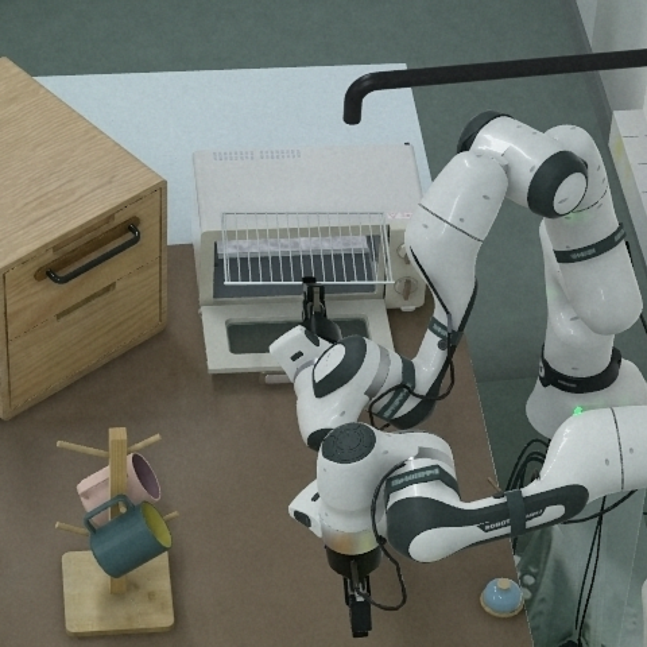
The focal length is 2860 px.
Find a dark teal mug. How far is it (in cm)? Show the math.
Position in the image: (130, 530)
Endpoints: (91, 551), (158, 513)
Size in the image = √((158 − 91)² + (551 − 513)²) = 77 px
Real size ≈ 11.7 cm
Depth = focal length × real size ÷ size in the image = 2860 × 11.7 ÷ 77 = 434.6 cm
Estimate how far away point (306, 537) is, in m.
4.398
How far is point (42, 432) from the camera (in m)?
4.522
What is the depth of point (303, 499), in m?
3.780
